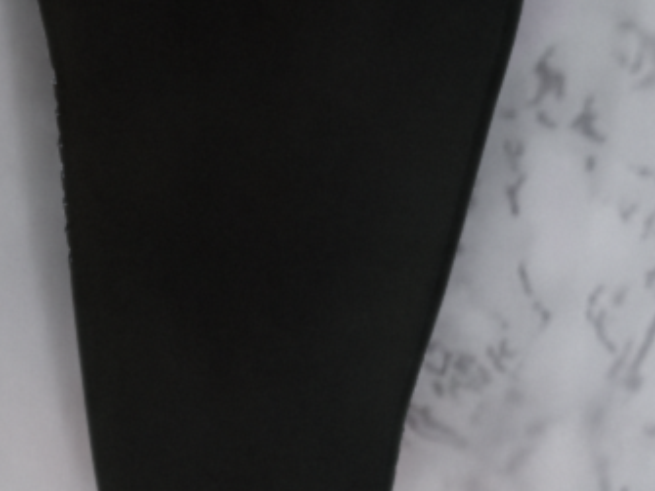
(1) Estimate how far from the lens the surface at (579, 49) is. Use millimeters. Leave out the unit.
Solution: 122
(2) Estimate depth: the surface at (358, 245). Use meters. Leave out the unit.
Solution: 0.112
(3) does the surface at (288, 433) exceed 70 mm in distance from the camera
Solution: yes
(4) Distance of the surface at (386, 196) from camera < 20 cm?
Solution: yes
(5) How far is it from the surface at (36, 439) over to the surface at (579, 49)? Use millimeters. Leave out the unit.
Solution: 76
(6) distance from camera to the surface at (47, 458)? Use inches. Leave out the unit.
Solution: 6.1
